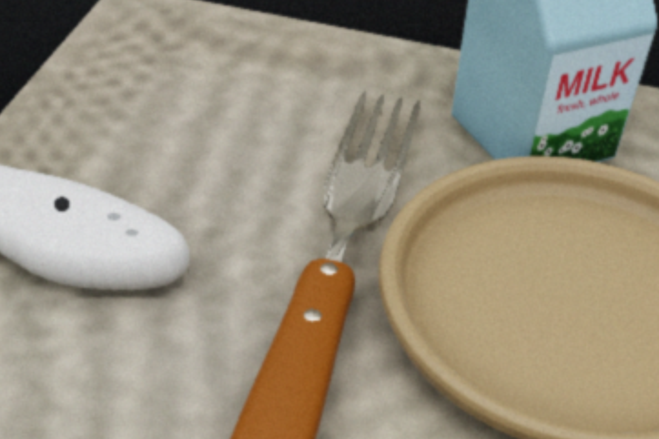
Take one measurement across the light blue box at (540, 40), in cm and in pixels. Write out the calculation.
True size ~ 6.4 cm
Endpoints: (464, 29), (647, 56)
Size in pixels = sqrt((647 - 464)**2 + (56 - 29)**2) = 185 px
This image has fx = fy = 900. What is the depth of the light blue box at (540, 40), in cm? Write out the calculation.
Depth = focal length * true size / size in pixels = 900 * 6.4 / 185 = 31.1 cm
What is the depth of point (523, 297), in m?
0.28
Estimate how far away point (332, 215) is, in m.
0.29
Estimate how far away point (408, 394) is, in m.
0.25
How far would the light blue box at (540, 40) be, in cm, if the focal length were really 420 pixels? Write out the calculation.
Depth = focal length * true size / size in pixels = 420 * 6.4 / 185 = 14.5 cm
